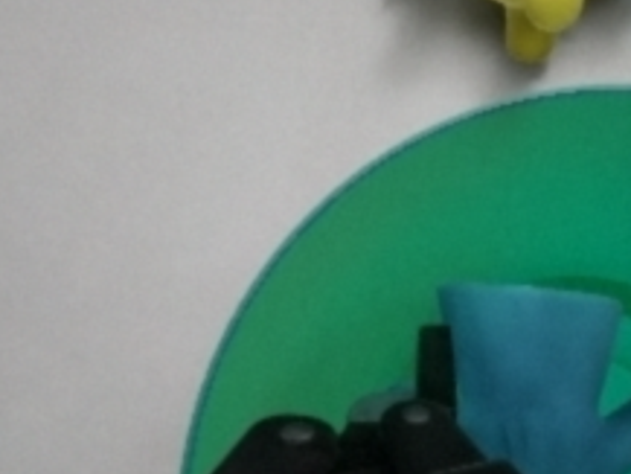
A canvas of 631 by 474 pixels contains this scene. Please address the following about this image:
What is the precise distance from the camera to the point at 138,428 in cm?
22.2

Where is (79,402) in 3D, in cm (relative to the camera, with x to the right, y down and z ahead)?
(-6.4, 4.7, 22.7)

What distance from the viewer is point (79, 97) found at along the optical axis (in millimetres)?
246

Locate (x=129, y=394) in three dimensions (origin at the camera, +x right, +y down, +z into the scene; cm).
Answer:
(-5.0, 4.4, 22.4)

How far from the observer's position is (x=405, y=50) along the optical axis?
22.9 cm

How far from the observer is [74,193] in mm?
240

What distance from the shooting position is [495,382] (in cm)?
16.8

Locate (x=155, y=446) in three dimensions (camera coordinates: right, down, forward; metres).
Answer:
(-0.042, 0.058, 0.220)

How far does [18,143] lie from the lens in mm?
247

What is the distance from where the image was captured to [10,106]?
0.819ft

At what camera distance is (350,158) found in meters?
0.226

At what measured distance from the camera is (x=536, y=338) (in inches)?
6.51
